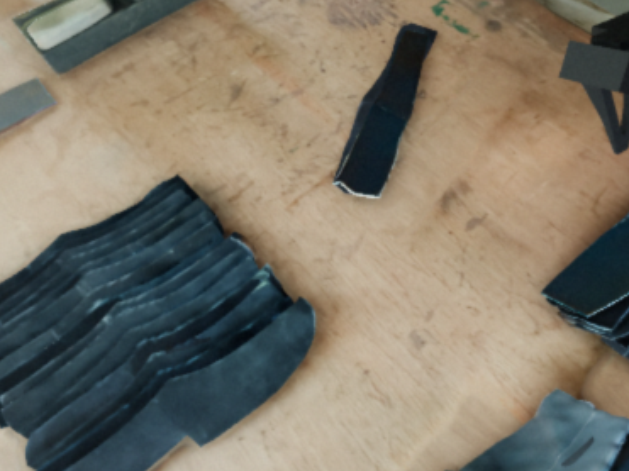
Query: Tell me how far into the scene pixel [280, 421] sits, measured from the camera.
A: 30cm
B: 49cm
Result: B
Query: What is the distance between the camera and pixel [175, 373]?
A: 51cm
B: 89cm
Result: A
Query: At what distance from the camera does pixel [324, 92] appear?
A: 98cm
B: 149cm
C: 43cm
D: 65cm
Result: D
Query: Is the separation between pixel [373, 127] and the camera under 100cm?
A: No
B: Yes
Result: B
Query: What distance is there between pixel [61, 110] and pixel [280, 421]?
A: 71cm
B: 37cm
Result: B
